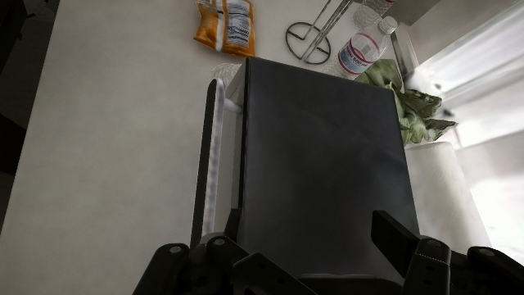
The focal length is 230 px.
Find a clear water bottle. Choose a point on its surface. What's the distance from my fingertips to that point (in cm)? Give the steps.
Where the fingertips would meet: at (302, 215), depth ~ 16.7 cm
Clear water bottle: at (355, 61), depth ~ 43.0 cm
Forward = object depth - fingertip depth = 43.0 - 16.7 = 26.3 cm
Right of the fingertips ~ 14.3 cm
Down from the fingertips ~ -20.7 cm
Distance = sqrt(forward**2 + right**2 + down**2) = sqrt(26.3**2 + 14.3**2 + (-20.7)**2) = 36.4 cm
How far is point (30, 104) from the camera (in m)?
1.001
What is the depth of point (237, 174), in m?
0.223
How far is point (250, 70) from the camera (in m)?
0.251
